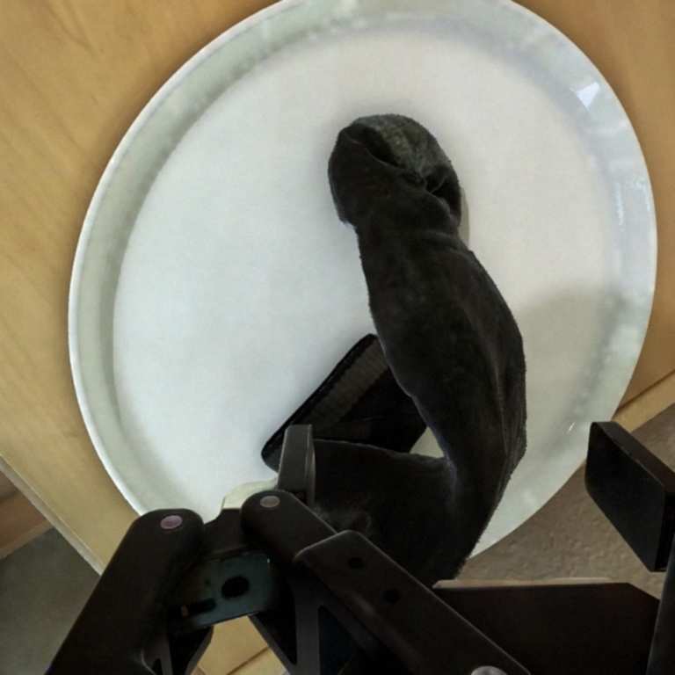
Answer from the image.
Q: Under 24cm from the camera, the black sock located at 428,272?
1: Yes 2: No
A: 1
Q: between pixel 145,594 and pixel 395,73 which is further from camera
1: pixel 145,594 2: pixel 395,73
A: 2
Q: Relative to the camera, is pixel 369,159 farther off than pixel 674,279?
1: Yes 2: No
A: 2
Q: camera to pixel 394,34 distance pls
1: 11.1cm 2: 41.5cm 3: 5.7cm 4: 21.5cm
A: 4
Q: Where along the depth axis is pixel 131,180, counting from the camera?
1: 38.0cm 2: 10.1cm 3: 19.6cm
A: 3
